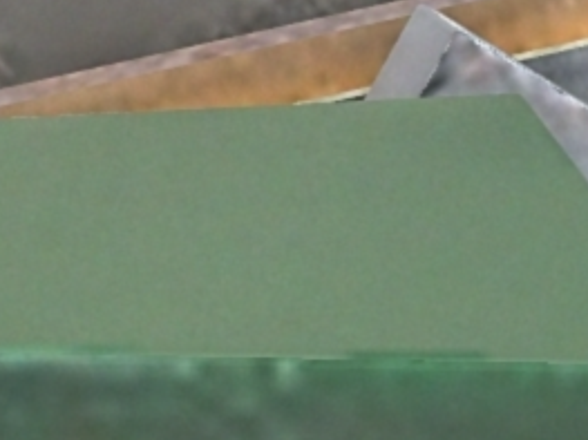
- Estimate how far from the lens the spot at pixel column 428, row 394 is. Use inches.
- 4.6in.
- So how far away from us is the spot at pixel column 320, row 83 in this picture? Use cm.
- Roughly 24.5cm.
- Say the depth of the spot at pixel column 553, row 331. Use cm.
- Roughly 12.2cm.
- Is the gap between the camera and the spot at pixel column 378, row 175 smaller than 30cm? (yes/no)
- Yes.
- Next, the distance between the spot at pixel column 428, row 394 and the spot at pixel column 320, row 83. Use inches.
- Roughly 5.2in in a straight line.
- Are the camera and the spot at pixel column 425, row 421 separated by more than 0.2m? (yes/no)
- No.
